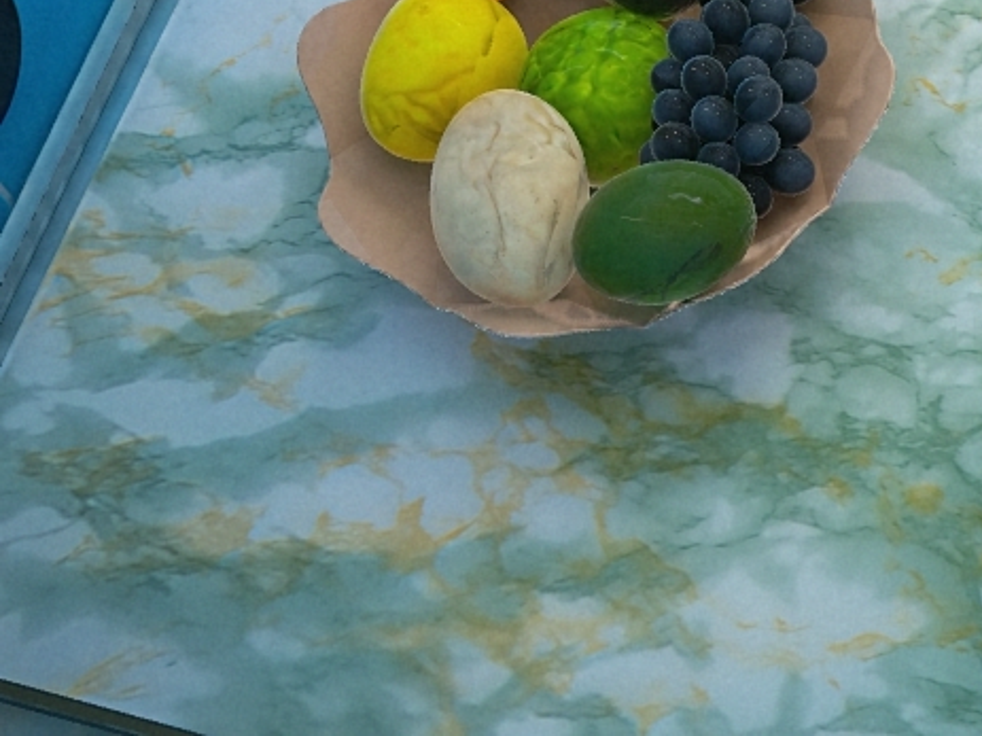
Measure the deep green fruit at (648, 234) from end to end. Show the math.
Physical size ≈ 7.4 cm
Edges: (570, 252), (754, 212)
Size in the image = √((754 - 570)² + (252 - 212)²) = 188 px
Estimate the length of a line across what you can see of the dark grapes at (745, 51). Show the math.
Physical size ≈ 6.5 cm
Edges: (666, 40), (822, 62)
Size in the image = √((822 - 666)² + (62 - 40)²) = 158 px
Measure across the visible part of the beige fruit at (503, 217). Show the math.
Physical size ≈ 8.4 cm
Edges: (487, 298), (528, 93)
Size in the image = √((528 - 487)² + (298 - 93)²) = 209 px
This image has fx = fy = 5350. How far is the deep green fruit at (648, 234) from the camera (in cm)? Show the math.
Depth = focal length × physical size / size in the image = 5350 × 7.4 / 188 = 210.6 cm
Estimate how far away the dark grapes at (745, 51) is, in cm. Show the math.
Depth = focal length × physical size / size in the image = 5350 × 6.5 / 158 = 220.1 cm
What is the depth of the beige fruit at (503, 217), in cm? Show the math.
Depth = focal length × physical size / size in the image = 5350 × 8.4 / 209 = 215.0 cm
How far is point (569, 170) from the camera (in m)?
2.121
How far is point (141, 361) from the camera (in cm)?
221.1
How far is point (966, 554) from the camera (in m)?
2.086
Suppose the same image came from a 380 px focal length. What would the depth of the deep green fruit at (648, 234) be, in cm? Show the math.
Depth = focal length × physical size / size in the image = 380 × 7.4 / 188 = 15.0 cm
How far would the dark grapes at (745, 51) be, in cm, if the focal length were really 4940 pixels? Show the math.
Depth = focal length × physical size / size in the image = 4940 × 6.5 / 158 = 203.2 cm
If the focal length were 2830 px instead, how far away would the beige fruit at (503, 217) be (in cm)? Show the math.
Depth = focal length × physical size / size in the image = 2830 × 8.4 / 209 = 113.7 cm
